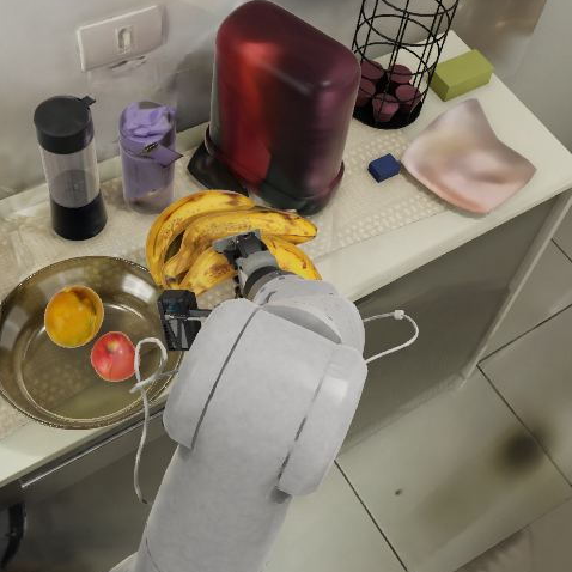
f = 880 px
Operator: I'm wondering whether the orange fruit near <64, 316> is less wide than 0.057 m. Answer yes or no.
Robot: No.
Operator: Which is nearer in depth, the orange fruit near <64, 316> or the olive-green box near <449, 83>? Answer in a sentence.
Robot: That's the orange fruit.
Operator: Compute the depth of the pale pink curved sheet near <476, 164> in camera coordinates. Answer in a sentence.
Robot: That's 1.47 m.
